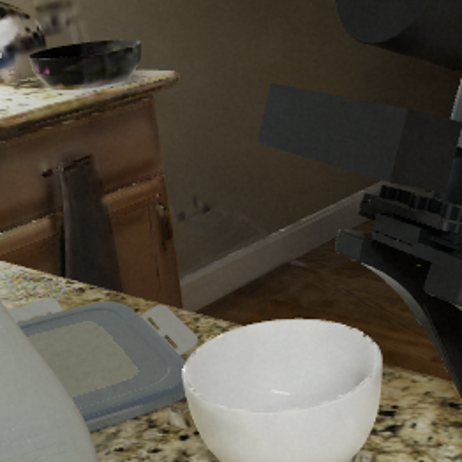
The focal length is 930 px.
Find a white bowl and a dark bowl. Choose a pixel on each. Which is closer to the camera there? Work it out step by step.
White bowl: pixel (307, 376), depth: about 55.1 cm
Dark bowl: pixel (48, 66), depth: about 178.5 cm
Comparison: 55.1 < 178.5
Closer to the camera: white bowl
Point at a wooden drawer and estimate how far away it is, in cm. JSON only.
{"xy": [18, 189], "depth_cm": 170.2}
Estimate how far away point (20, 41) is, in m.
1.972
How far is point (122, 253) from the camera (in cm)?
193.0
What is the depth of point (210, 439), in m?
0.481
